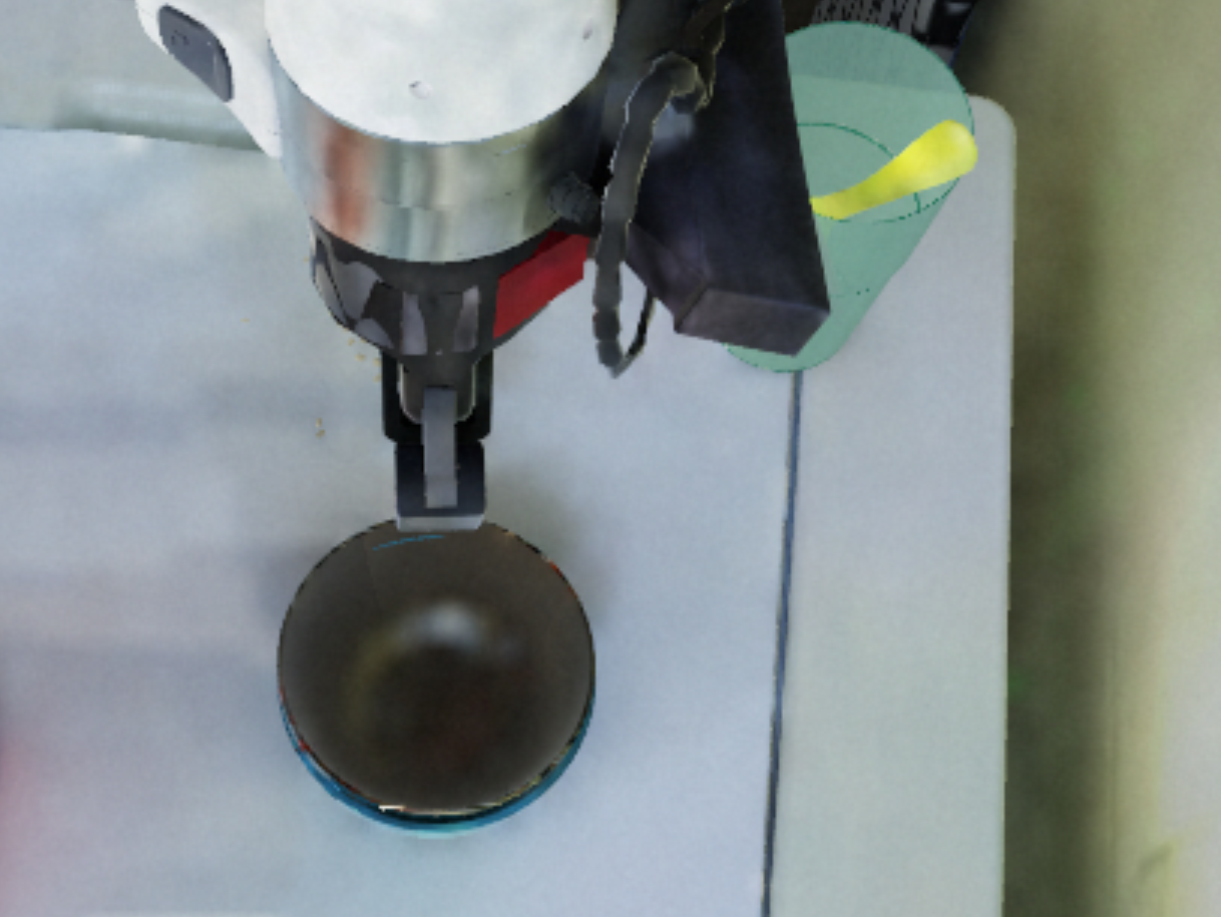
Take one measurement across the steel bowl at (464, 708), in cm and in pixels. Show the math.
Physical size ~ 11.7 cm
Edges: (276, 667), (594, 667)
Apparent size = 594 - 276 = 318 px
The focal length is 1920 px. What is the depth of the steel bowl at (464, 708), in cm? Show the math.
Depth = focal length * physical size / apparent size = 1920 * 11.7 / 318 = 70.6 cm
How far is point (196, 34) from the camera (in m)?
0.51
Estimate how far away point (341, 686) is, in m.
0.75
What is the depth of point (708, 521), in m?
0.79
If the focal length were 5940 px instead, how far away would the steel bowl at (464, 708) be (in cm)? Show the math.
Depth = focal length * physical size / apparent size = 5940 * 11.7 / 318 = 218.5 cm
